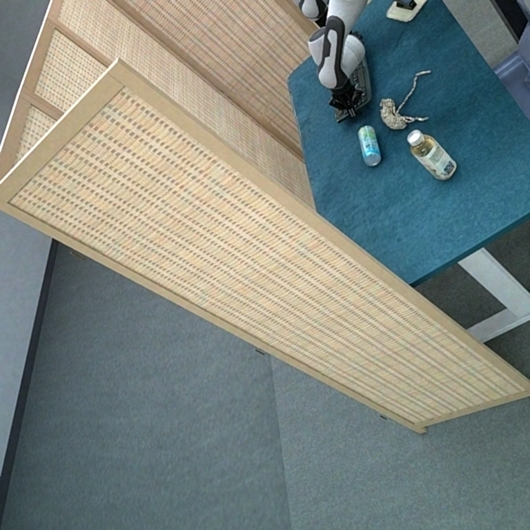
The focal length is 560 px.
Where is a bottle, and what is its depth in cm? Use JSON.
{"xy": [431, 148], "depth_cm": 155.5}
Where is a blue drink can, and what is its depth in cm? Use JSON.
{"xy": [368, 135], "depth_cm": 190.5}
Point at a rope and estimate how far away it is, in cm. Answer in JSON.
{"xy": [393, 122], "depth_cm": 186.9}
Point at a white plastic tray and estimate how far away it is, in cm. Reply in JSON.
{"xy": [404, 12], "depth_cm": 216.8}
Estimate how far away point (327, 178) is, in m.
2.046
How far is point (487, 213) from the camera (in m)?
1.489
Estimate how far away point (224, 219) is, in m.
1.260
